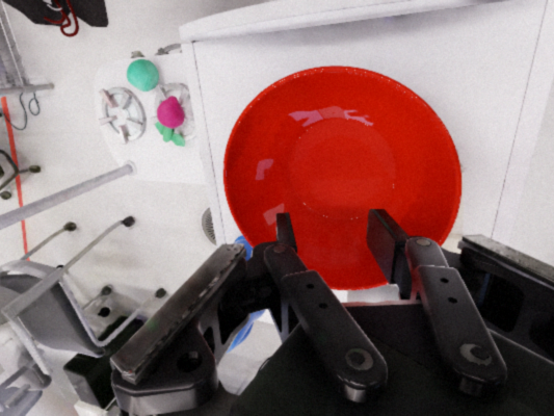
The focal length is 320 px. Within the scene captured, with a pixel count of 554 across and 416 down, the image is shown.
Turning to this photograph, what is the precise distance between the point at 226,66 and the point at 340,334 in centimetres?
24.0

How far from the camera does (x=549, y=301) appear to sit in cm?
9.6

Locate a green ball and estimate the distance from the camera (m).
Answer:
(146, 76), 0.675 m

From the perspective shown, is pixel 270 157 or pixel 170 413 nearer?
pixel 170 413

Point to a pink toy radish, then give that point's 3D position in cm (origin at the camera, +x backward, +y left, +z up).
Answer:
(168, 121), at (-68.3, 23.4, 18.8)

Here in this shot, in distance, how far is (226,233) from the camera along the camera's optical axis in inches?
13.18

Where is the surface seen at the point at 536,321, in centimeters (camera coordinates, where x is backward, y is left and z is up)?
(-10.3, -8.1, -3.6)

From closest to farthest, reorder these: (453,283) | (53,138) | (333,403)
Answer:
(333,403)
(453,283)
(53,138)

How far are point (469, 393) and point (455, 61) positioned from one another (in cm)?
20.4

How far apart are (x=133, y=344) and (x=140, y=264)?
1850 millimetres

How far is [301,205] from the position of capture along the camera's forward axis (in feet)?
0.92

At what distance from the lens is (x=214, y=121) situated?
0.28m

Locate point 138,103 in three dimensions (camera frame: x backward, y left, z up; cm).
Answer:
(-75.9, 33.3, 25.1)

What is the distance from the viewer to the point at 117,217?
65.29 inches

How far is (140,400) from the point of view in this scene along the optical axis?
69 millimetres

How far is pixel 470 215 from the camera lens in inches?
9.49

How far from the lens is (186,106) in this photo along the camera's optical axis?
720 mm

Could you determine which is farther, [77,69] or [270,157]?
[77,69]

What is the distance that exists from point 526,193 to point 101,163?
1693 millimetres
